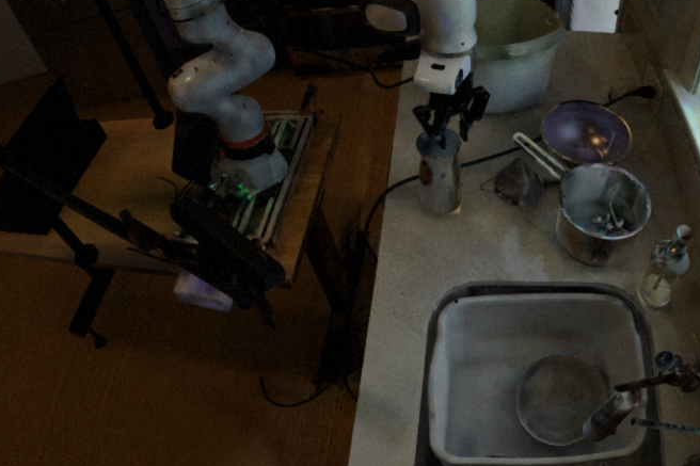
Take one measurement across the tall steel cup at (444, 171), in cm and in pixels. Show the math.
Physical span ~ 7.6 cm
Edges: (419, 172), (460, 171)
Span in pixels = sqrt((460 - 419)**2 + (172 - 171)**2) = 41 px
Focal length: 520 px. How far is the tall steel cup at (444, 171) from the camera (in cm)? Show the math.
Distance = focal length * physical span / span in pixels = 520 * 7.6 / 41 = 96.4 cm
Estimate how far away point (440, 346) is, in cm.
86.7
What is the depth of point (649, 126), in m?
1.057
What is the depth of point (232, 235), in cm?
58.7
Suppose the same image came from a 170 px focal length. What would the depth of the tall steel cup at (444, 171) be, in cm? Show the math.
Distance = focal length * physical span / span in pixels = 170 * 7.6 / 41 = 31.5 cm
